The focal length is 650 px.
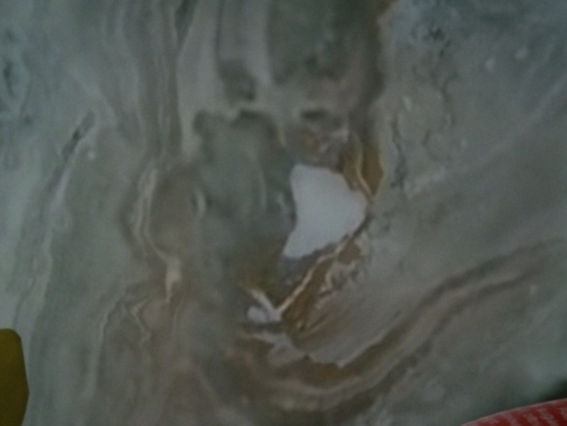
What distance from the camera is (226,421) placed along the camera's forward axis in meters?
0.161

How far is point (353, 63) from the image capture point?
0.137 m

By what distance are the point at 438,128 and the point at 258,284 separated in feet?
0.176

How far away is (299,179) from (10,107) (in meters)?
0.064

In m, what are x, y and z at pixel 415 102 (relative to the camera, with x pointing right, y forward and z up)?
(0.028, 0.139, 0.024)

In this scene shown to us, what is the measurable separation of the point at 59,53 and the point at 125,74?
0.014 metres

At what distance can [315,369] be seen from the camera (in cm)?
15.7

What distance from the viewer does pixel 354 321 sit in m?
0.153

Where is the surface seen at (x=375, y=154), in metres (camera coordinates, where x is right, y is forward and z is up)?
(0.020, 0.142, 0.013)

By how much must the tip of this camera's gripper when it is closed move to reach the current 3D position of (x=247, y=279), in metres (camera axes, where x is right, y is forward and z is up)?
(-0.011, 0.049, 0.008)

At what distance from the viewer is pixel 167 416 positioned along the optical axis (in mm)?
160

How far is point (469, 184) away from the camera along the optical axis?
0.144 meters

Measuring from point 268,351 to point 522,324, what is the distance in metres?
0.061

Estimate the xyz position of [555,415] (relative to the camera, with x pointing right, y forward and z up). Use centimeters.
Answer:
(5.7, 13.6, -4.2)

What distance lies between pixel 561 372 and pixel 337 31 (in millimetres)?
98

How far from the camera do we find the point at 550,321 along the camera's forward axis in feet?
0.506

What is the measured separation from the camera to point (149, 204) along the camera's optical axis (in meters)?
0.145

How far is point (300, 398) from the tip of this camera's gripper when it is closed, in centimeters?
6.2

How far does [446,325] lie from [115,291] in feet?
0.256

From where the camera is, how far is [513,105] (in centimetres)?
14.0

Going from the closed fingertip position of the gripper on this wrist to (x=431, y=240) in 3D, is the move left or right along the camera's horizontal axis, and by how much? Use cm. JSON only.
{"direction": "right", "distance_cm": 3.1}

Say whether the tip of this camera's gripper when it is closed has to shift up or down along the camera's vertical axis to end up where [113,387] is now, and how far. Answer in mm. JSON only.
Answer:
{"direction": "down", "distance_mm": 19}
